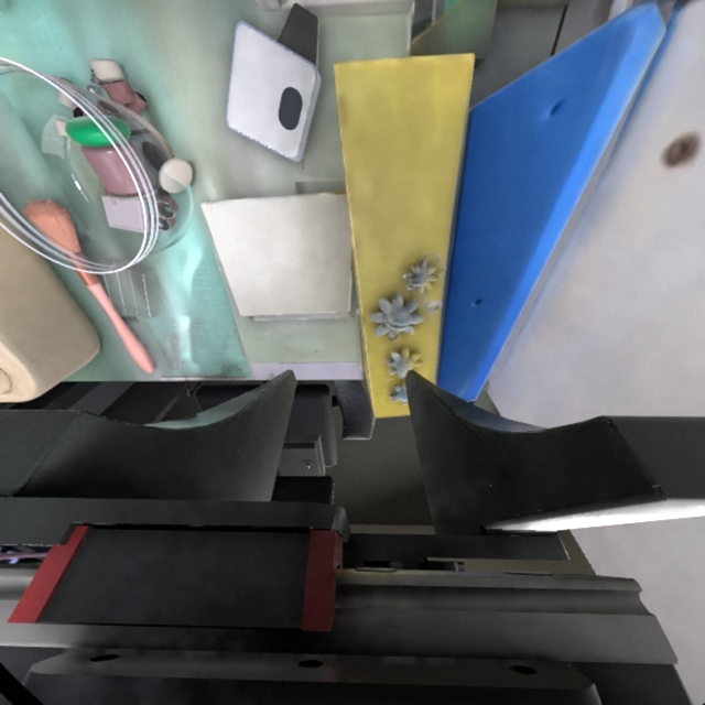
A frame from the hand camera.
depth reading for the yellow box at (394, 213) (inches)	6.1
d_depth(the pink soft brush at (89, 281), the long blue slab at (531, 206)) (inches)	3.8
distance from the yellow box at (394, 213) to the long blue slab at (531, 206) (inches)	3.2
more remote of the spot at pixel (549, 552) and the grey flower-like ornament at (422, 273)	grey flower-like ornament at (422, 273)
